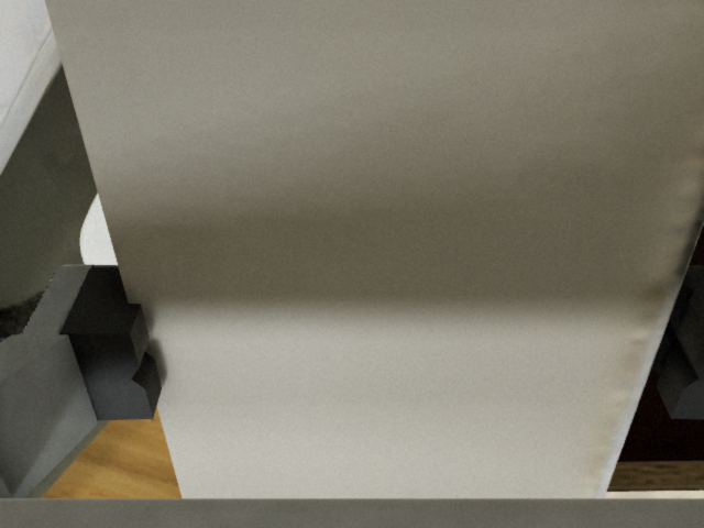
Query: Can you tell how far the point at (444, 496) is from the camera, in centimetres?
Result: 12.7
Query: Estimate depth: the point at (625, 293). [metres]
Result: 0.097
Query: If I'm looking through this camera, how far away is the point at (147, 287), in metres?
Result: 0.097
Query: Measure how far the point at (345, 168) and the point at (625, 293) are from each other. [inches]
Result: 1.7
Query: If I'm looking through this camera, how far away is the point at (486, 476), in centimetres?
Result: 12.4
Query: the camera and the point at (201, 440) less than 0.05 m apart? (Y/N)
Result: N
